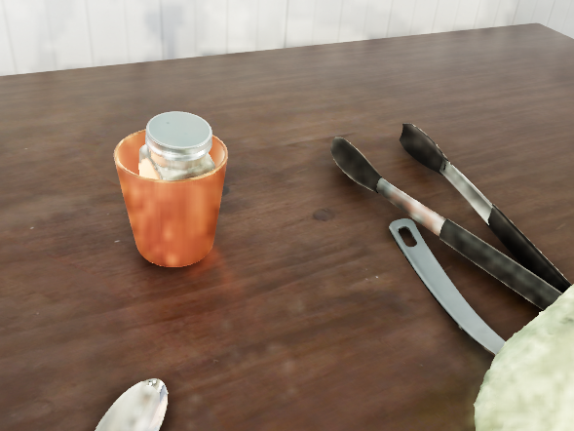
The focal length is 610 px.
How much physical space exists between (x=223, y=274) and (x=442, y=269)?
168 millimetres

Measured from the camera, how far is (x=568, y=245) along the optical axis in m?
0.518

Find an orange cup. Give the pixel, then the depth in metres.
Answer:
[187, 235], 0.433 metres

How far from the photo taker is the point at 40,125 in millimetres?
617

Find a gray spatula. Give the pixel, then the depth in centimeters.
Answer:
(422, 257), 48.3 centimeters

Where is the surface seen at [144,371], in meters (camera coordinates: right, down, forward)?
(-0.087, 0.095, 0.378)

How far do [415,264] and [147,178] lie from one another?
216 mm

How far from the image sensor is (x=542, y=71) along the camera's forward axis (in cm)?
85.3

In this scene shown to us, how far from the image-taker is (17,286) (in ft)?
1.413

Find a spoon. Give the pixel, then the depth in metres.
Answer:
(143, 413), 0.345 metres

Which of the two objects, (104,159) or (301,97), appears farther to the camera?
(301,97)

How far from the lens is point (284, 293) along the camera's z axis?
0.443 m

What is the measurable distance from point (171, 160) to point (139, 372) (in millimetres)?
134

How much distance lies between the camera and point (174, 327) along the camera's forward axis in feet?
1.343

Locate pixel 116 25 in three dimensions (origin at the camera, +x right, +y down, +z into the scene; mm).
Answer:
(-204, -227, 745)

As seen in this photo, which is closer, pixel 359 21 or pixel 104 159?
pixel 104 159

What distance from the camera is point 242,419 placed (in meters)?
0.354

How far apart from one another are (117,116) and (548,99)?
0.526 meters

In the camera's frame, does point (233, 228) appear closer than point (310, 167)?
Yes

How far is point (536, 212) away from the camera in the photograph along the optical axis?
0.556m
